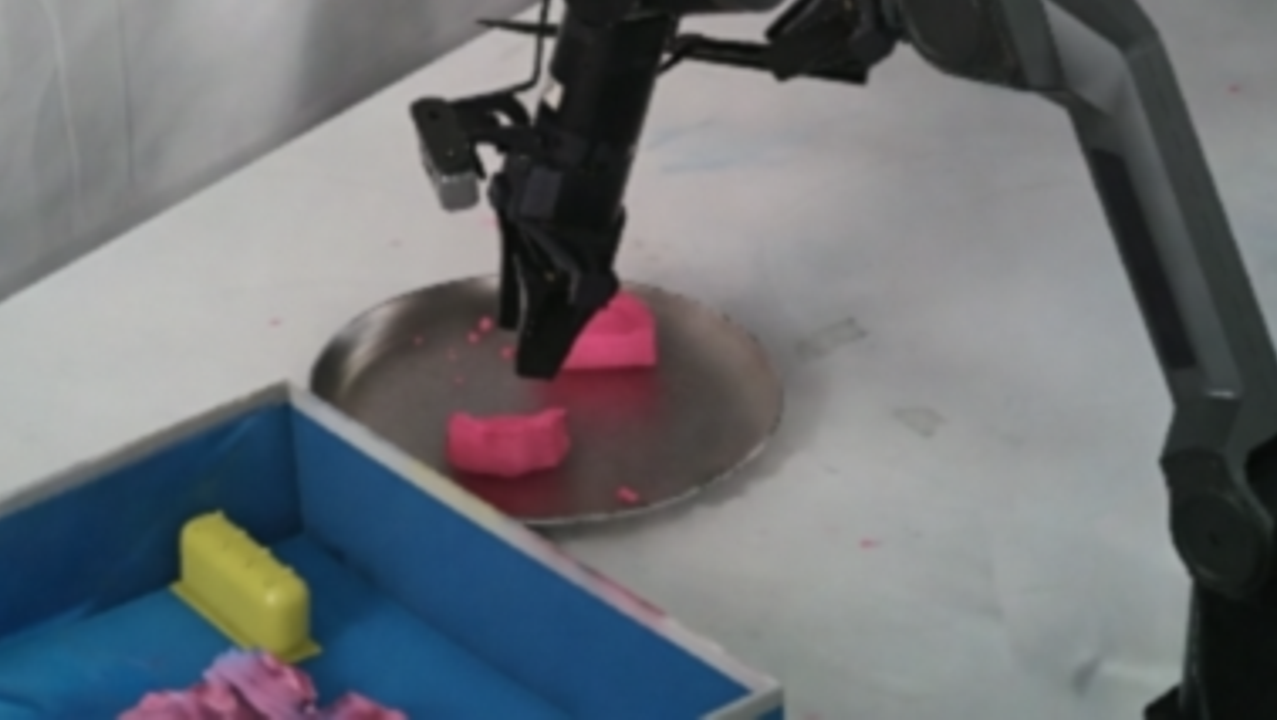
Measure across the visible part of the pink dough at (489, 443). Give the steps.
Actual size: about 6.6 cm
Opposite edges: (446, 445), (567, 441)
Size in pixels = sqrt((567 - 446)^2 + (445 - 441)^2) = 121 px
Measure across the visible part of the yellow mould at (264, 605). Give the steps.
Actual size: about 9.5 cm
Opposite edges: (182, 539), (320, 651)
Size in pixels = sqrt((320 - 182)^2 + (651 - 539)^2) = 178 px
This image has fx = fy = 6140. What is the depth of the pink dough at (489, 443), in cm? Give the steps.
Distance from the camera = focal length * actual size / size in pixels = 6140 * 6.6 / 121 = 334.9 cm
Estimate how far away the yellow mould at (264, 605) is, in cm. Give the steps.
Distance from the camera = focal length * actual size / size in pixels = 6140 * 9.5 / 178 = 327.7 cm
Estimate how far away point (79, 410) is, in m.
3.38
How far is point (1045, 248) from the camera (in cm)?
354.7
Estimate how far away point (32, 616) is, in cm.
316.1
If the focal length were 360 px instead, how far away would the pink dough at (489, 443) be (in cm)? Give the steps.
Distance from the camera = focal length * actual size / size in pixels = 360 * 6.6 / 121 = 19.6 cm
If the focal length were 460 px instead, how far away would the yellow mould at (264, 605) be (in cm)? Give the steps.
Distance from the camera = focal length * actual size / size in pixels = 460 * 9.5 / 178 = 24.6 cm
